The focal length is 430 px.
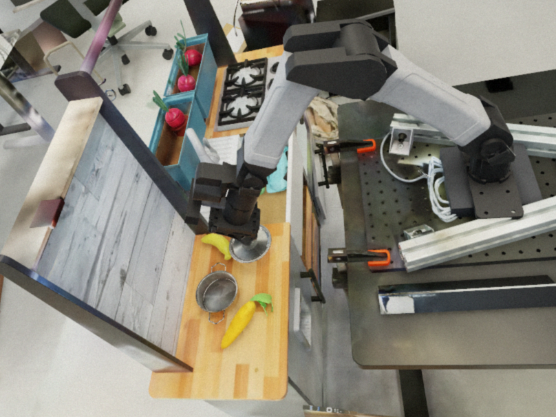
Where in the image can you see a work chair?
[79, 12]

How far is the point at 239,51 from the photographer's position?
2.087m

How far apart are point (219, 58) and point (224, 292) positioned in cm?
85.2

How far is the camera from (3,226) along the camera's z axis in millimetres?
2149

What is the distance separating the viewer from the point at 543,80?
92.5 cm

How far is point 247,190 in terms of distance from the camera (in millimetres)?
721

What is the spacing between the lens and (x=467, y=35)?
2.087 meters

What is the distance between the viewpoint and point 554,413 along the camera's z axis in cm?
119.9

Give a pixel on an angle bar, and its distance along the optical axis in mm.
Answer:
[418,294], 713 mm

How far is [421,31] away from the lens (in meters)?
2.188

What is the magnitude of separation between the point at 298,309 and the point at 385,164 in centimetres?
40.1

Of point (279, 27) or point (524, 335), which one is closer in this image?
point (524, 335)

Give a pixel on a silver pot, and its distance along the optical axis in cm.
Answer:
(219,294), 98.0 cm

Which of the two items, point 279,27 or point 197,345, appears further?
point 279,27

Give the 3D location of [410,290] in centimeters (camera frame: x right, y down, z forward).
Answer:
(21.7, 13.4, 72.5)

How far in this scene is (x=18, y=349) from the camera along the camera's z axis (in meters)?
1.716

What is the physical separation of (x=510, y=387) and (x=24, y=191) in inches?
91.83

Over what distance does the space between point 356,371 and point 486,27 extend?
171.9 centimetres

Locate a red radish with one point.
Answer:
(187,82)

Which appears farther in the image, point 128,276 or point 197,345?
point 197,345

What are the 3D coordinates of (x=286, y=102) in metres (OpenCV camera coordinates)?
(0.012, -0.147, 0.596)
